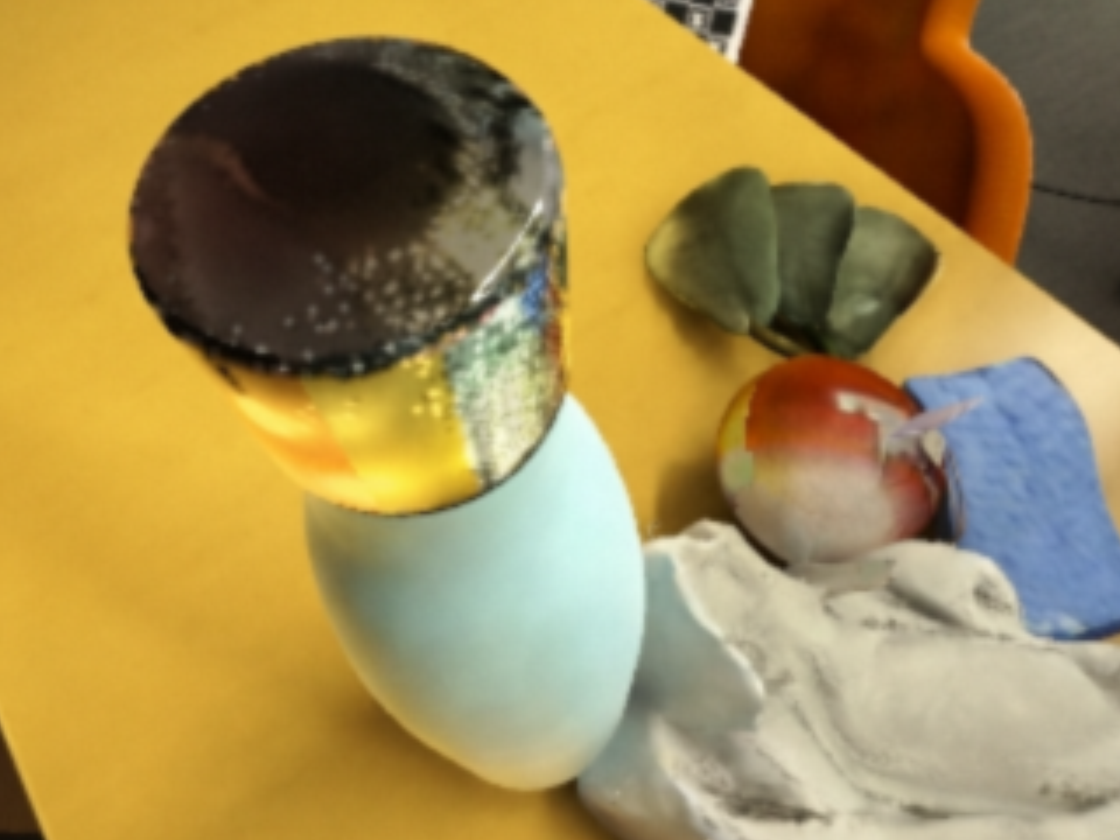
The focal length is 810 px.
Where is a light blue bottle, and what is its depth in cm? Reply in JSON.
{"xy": [477, 649], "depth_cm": 11.8}
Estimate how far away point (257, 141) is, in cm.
6.6
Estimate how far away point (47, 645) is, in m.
0.318
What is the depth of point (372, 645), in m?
0.124
